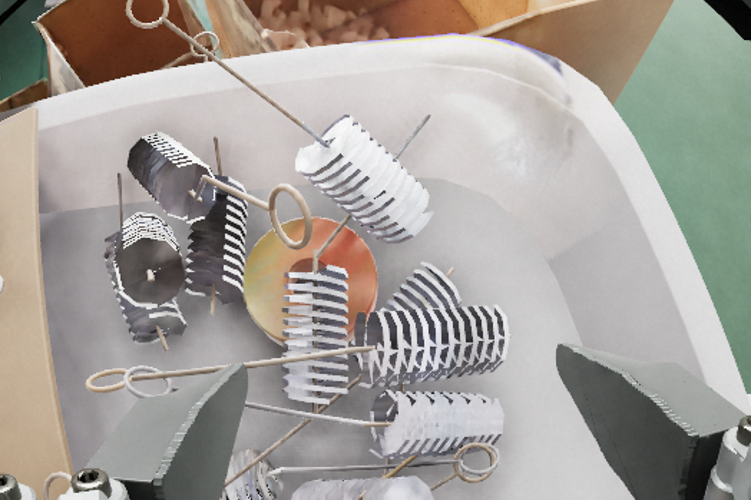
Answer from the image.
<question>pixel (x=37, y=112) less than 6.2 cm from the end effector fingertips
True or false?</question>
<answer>False</answer>
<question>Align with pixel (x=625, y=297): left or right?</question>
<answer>Right</answer>
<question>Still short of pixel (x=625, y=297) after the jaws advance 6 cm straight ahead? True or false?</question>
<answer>False</answer>
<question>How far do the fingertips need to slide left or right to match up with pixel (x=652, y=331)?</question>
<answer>Right: 3.3 in</answer>
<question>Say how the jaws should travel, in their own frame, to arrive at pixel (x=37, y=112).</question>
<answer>Left: 5.1 in; up: 2.7 in; forward: 2.0 in</answer>
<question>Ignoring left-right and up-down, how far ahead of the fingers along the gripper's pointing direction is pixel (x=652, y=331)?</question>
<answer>0.9 in</answer>
